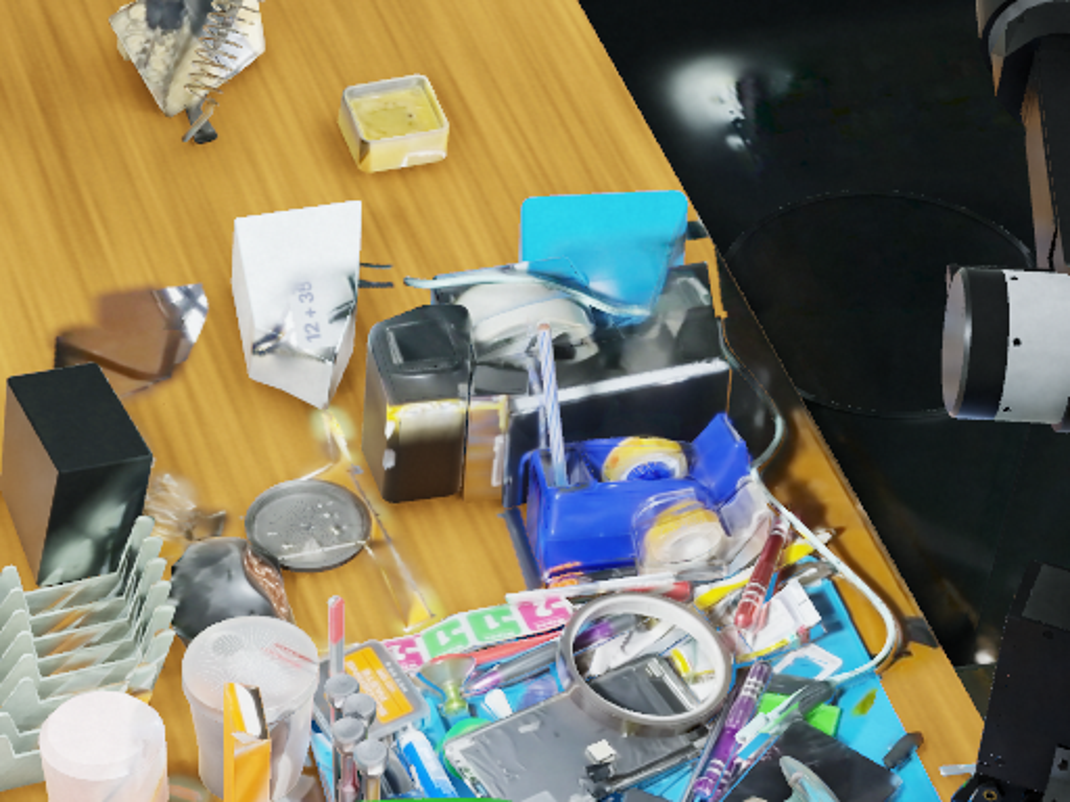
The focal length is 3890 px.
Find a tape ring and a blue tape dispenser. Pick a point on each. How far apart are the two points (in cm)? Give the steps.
Tape ring: at (611, 715), depth: about 196.3 cm
Blue tape dispenser: at (584, 521), depth: about 205.0 cm
Offset across the image: about 9.6 cm
Depth offset = 205.0 - 196.3 = 8.7 cm
Straight-line distance = sqrt(offset across the image^2 + depth offset^2) = sqrt(9.6^2 + 8.7^2) = 13.0 cm
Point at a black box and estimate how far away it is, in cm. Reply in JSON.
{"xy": [80, 473], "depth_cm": 197.6}
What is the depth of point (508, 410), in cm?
204.5
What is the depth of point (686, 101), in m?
3.294
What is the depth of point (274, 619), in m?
1.931
